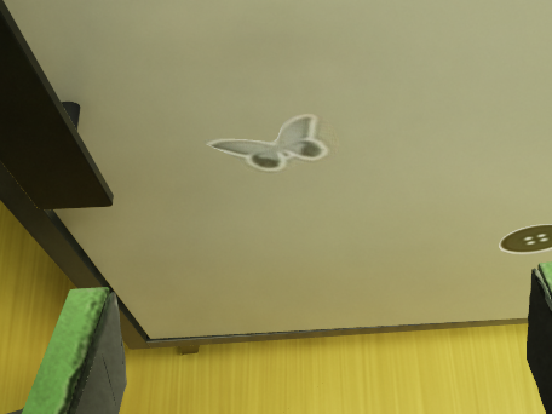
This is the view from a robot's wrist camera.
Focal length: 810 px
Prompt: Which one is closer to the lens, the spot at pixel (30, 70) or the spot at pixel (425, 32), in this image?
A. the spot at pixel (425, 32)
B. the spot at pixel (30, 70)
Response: B.

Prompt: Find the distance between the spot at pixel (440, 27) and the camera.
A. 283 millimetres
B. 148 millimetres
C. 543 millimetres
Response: A.

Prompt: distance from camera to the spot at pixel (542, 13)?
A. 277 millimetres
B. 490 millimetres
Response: A.

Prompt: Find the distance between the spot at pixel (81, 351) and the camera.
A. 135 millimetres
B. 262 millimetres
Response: A.

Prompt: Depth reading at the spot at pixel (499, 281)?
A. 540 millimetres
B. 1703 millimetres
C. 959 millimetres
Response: A.

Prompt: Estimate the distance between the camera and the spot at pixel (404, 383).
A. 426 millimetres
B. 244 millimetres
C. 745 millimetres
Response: C.

